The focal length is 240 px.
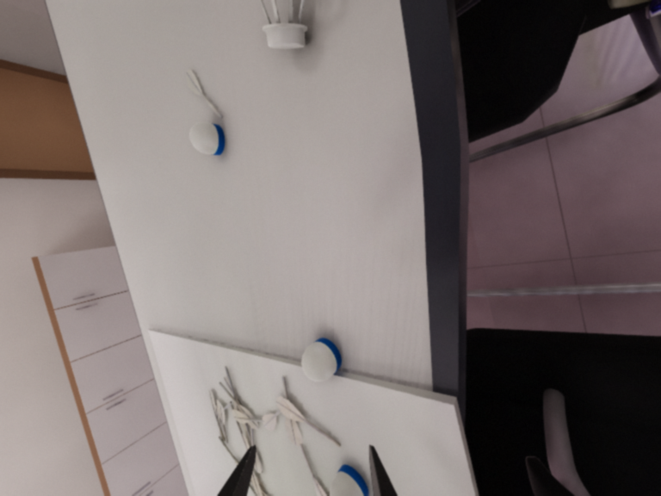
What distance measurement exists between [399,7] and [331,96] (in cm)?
4.9

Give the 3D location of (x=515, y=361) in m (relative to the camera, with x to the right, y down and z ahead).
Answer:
(0.268, 0.164, 0.345)

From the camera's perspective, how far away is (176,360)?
1.392 feet

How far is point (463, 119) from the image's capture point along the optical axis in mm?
116

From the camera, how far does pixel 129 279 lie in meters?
0.54

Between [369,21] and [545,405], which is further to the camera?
[545,405]

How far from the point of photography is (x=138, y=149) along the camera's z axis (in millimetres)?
352

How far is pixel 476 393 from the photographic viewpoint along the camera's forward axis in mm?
387

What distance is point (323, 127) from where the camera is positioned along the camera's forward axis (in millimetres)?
149

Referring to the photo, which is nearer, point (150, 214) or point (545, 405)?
point (545, 405)

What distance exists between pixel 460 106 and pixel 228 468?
1.711 feet

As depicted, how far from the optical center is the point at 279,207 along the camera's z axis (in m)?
0.19

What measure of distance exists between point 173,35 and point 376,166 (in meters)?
0.27

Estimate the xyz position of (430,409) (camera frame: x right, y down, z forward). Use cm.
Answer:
(5.6, 9.0, 13.4)

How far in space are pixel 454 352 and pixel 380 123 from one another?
0.13m

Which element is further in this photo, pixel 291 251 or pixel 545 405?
pixel 545 405

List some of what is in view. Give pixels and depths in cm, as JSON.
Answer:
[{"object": "white feather", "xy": [284, 405], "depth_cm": 22.2}]

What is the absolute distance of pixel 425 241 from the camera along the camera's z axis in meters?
0.12
